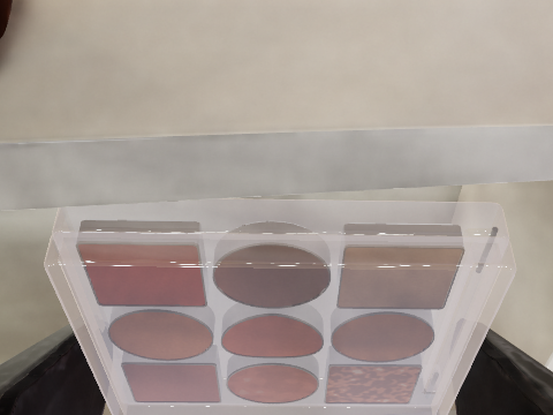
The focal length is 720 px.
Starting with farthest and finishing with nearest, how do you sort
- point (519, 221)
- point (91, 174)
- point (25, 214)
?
point (25, 214)
point (519, 221)
point (91, 174)

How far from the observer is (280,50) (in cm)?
11.5

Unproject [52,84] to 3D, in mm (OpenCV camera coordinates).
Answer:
(-33, -18, 108)

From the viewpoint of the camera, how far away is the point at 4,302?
247 mm

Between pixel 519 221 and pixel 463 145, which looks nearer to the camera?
pixel 463 145

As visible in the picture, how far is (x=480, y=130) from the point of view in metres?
0.105

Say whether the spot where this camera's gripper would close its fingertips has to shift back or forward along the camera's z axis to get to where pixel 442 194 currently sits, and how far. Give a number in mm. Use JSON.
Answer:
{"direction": "forward", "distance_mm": 80}

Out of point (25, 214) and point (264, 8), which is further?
point (25, 214)

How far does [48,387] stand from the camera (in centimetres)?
11.4

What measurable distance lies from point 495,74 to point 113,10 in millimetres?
64

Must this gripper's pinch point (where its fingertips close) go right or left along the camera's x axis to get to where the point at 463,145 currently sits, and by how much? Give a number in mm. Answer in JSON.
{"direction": "right", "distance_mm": 27}

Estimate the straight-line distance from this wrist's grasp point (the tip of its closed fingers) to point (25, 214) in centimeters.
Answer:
10.5

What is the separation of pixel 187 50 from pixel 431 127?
1.59 inches

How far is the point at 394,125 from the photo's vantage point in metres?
0.104

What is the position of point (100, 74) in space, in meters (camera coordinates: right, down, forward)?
(-0.027, -0.020, 0.110)

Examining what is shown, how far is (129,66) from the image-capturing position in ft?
0.365

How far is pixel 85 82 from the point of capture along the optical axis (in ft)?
0.356

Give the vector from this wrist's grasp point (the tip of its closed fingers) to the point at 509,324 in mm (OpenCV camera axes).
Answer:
(61, 10, 46)

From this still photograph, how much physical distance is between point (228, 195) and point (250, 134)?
0.043 ft

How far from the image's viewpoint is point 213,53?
11.4cm

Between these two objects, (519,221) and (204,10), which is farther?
(519,221)

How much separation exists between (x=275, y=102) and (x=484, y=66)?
0.035m

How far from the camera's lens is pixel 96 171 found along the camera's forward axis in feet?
0.346

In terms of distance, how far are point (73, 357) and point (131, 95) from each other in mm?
48

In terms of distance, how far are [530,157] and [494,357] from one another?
34 millimetres

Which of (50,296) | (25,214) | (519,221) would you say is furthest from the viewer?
(50,296)

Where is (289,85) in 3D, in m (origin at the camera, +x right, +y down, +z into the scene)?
(0.002, -0.018, 0.109)
